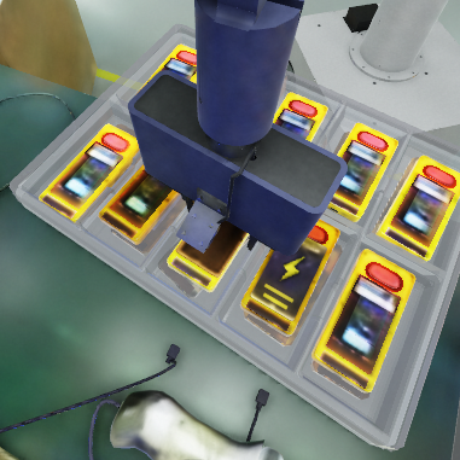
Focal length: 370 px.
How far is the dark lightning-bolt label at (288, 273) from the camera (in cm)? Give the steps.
Physical size ≈ 4.8 cm
Edges: (268, 262), (310, 285)
Size in the image = sqrt((310 - 268)^2 + (285 - 262)^2) = 48 px
Distance = focal length * physical size / size in the image = 370 * 4.8 / 48 = 37.0 cm
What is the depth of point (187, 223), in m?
0.300
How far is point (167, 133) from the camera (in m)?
0.247
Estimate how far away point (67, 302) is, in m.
0.407
